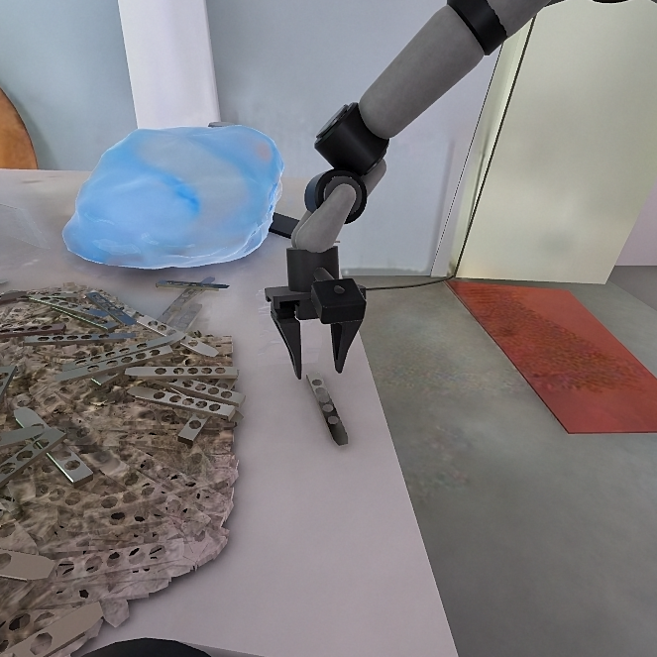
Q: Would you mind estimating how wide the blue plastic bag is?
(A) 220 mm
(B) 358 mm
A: B
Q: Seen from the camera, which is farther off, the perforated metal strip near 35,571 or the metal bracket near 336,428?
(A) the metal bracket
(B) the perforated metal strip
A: A
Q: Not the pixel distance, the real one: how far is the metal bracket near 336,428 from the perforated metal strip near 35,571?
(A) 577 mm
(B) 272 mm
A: B
